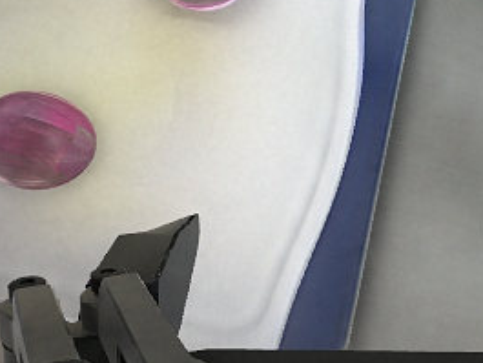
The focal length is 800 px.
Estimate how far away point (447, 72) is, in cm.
37.8
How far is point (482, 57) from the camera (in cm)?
38.2
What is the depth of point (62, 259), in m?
0.33
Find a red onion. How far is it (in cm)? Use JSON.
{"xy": [44, 150], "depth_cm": 33.1}
